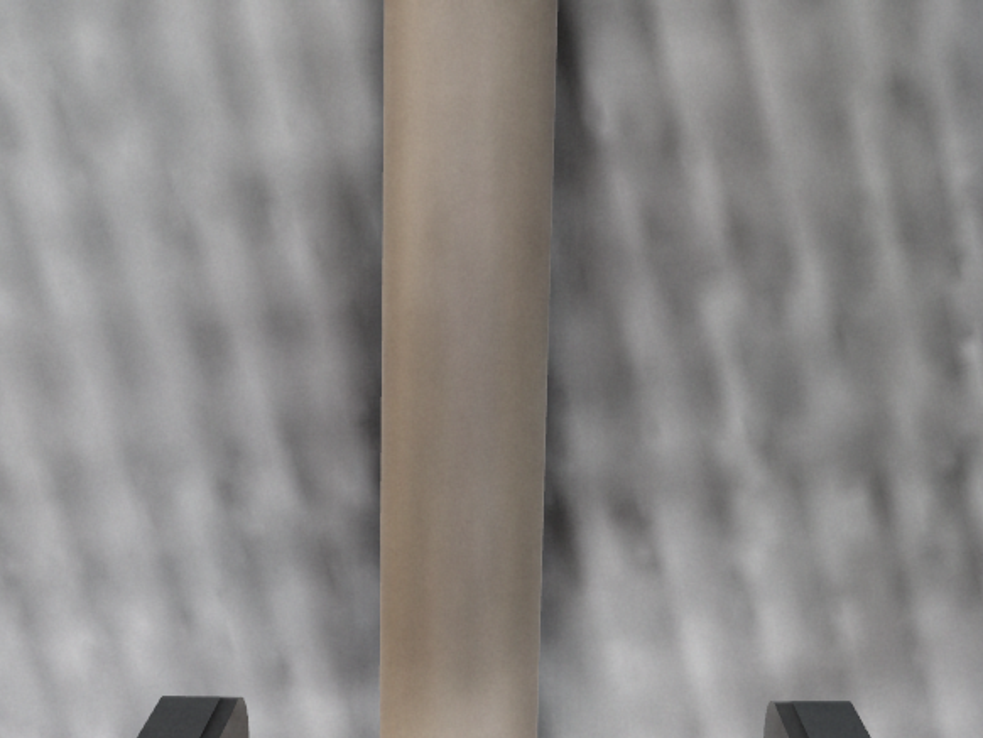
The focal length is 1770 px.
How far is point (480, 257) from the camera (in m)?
0.156
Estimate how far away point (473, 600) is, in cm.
16.3
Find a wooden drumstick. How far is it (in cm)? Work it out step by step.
Location: (451, 110)
Edge pixels: (380, 485), (543, 486)
Size in pixels = √((543 − 380)² + (486 − 485)²) = 163 px
Physical size ≈ 1.5 cm
Depth = focal length × physical size ÷ size in pixels = 1770 × 1.5 ÷ 163 = 16.3 cm
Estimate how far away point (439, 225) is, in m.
0.156
